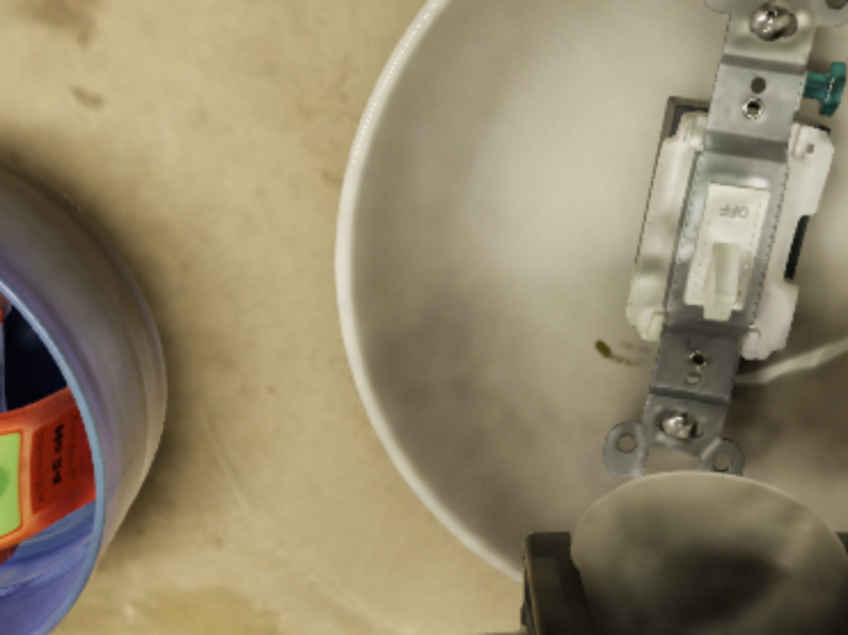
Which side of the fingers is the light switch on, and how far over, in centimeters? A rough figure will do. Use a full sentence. The horizontal offset in the image from the tool tip to the light switch is 2cm right.
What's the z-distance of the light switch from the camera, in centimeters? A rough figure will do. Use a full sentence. Along the camera's viewing axis, the light switch is 21cm out.
